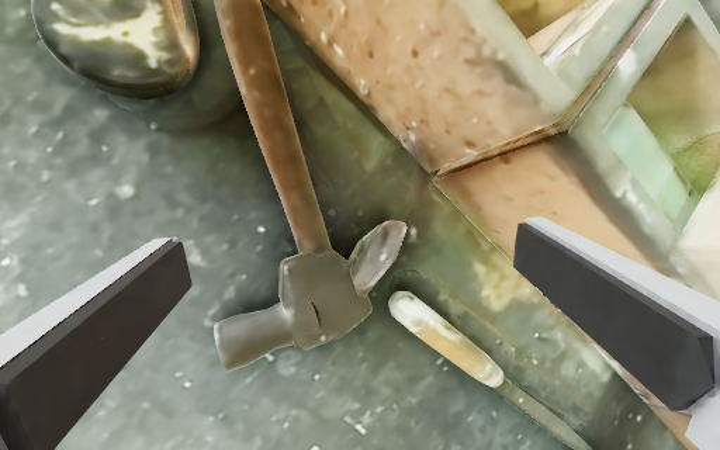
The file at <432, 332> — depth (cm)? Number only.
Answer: 20.0
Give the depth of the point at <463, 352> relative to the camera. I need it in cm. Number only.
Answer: 20.7
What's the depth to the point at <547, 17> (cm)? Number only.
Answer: 19.1
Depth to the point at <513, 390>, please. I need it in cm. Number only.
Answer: 23.2
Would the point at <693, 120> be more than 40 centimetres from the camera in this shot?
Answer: nope
